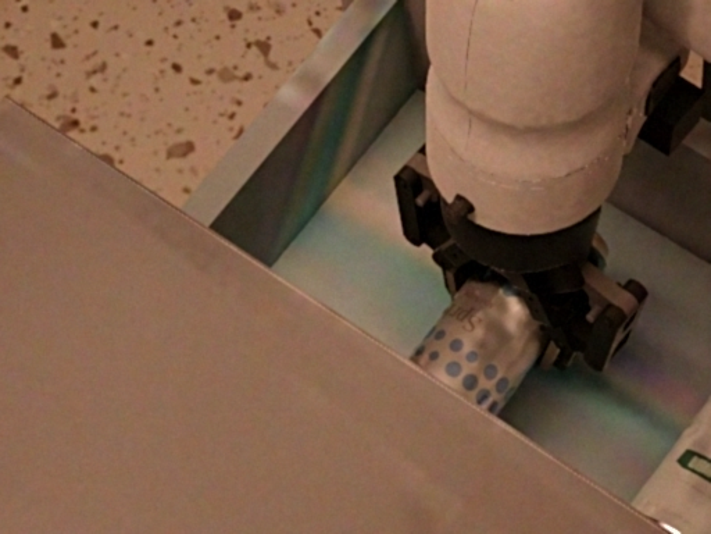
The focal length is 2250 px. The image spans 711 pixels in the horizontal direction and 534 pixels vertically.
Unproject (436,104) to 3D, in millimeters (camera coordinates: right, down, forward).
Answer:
(35, -69, 958)

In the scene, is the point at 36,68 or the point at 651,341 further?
the point at 36,68

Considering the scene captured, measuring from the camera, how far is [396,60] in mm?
1235

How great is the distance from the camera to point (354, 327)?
38.40 inches

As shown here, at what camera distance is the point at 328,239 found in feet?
4.09

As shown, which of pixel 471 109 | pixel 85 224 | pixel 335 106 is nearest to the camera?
pixel 471 109

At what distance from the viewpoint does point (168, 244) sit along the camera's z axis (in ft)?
3.29

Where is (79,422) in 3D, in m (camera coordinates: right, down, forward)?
(-0.119, 0.067, 0.970)

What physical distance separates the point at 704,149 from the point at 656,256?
11.7 centimetres

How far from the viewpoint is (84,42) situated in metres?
2.06

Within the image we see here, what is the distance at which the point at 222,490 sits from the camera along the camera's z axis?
95.0cm

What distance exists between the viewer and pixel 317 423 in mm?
958

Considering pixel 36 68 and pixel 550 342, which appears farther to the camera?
pixel 36 68

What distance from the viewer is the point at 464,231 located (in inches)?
40.33

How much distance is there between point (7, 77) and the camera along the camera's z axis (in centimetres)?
205.4

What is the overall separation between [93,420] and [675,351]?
0.36 m

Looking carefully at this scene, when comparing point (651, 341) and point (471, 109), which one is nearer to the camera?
point (471, 109)

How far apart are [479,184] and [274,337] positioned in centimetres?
11.1

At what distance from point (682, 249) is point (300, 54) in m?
0.86

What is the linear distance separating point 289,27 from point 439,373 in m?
0.98

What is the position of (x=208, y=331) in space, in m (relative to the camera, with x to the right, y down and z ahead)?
(-0.064, 0.028, 0.982)

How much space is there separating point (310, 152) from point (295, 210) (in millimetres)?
41

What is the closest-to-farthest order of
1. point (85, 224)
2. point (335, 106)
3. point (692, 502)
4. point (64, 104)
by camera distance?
point (85, 224) → point (692, 502) → point (335, 106) → point (64, 104)
